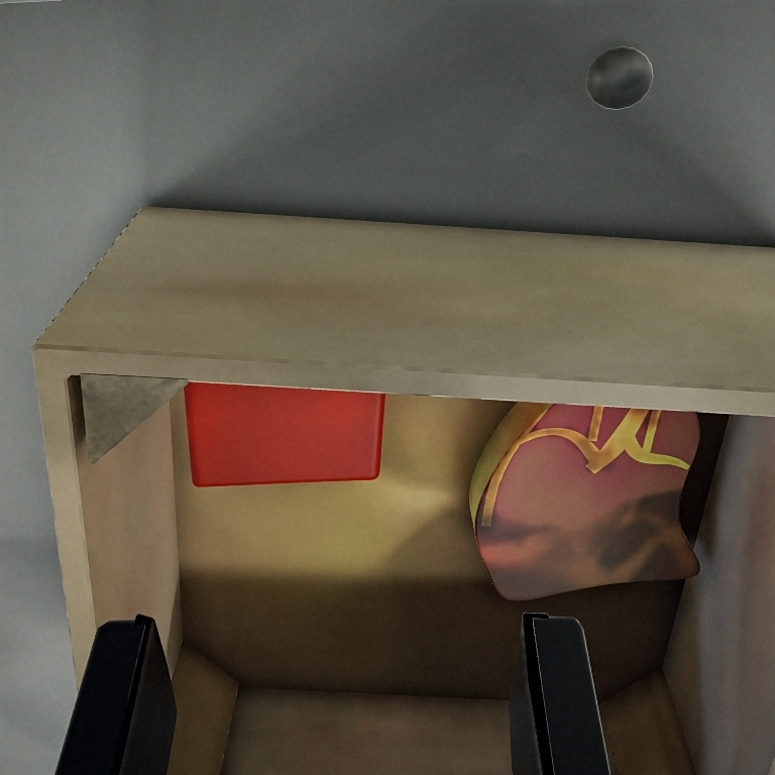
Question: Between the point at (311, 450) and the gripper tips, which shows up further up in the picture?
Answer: the point at (311, 450)

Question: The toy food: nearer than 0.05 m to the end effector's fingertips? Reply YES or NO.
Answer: NO

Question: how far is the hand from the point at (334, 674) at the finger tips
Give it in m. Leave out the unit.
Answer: 0.125

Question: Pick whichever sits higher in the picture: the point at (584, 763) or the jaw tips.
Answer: the jaw tips

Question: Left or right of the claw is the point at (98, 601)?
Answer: left

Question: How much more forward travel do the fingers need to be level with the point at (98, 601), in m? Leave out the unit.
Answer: 0.026

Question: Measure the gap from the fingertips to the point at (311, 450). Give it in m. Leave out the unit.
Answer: 0.049

